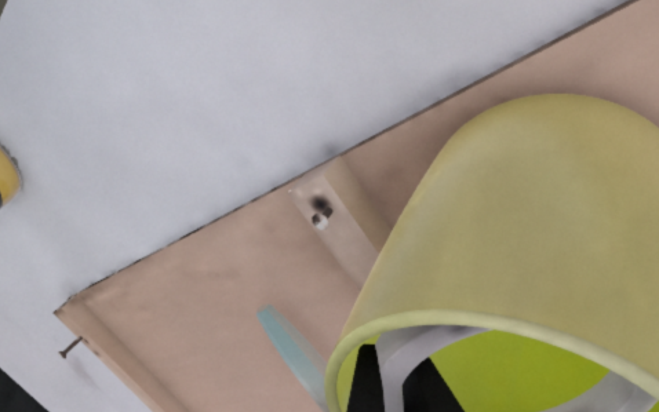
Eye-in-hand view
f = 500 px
Q: what is distance of the surface at column 392, row 276 to the camera
A: 101mm.
Q: For my depth test, please say which of the surface at column 521, row 168 and the surface at column 199, row 386 is the farther object.
A: The surface at column 199, row 386.
Q: Need to know the nearer one: the surface at column 611, row 354 or the surface at column 607, row 168.
A: The surface at column 611, row 354.
Q: Which is more close to camera, the surface at column 388, row 259 or the surface at column 199, row 382?
A: The surface at column 388, row 259.
